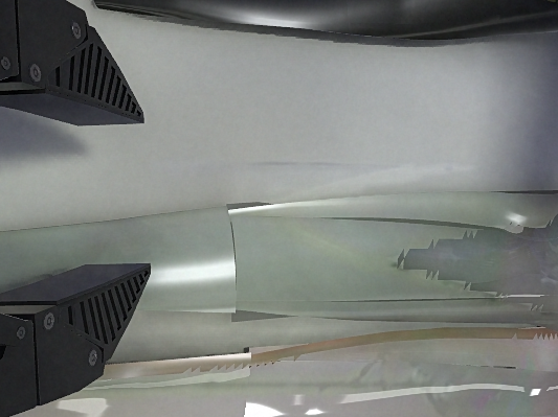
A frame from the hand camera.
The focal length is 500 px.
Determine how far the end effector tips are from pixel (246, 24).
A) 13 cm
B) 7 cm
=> A) 13 cm
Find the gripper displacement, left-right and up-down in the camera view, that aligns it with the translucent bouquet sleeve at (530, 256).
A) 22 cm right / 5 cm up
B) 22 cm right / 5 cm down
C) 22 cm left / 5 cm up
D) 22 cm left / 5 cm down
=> B) 22 cm right / 5 cm down
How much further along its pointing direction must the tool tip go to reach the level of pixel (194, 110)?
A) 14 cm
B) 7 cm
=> B) 7 cm
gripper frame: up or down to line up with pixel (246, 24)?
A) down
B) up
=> B) up
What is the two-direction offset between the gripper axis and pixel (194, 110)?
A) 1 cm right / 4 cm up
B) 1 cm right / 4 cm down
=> A) 1 cm right / 4 cm up
